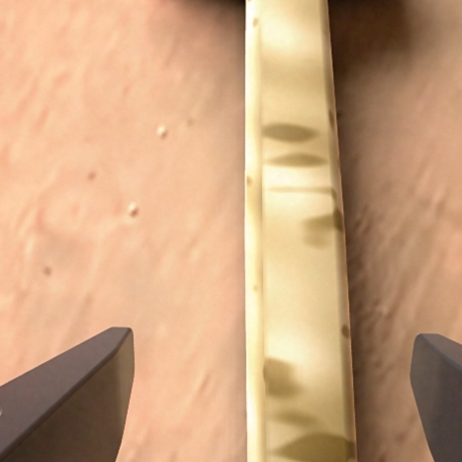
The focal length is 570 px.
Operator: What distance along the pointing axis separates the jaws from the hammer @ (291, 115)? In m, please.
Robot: 0.040 m in the pointing direction.
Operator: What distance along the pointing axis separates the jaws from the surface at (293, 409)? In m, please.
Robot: 0.009 m in the pointing direction.
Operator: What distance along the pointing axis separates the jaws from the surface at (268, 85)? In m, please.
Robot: 0.044 m in the pointing direction.
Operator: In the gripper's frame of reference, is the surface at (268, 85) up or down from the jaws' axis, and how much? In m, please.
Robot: For the arm to point straight at the surface at (268, 85), its up/down shift in the gripper's own frame is 0.048 m up.
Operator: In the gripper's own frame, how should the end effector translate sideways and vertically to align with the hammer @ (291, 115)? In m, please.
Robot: Move the gripper 0.006 m right and 0.042 m up.
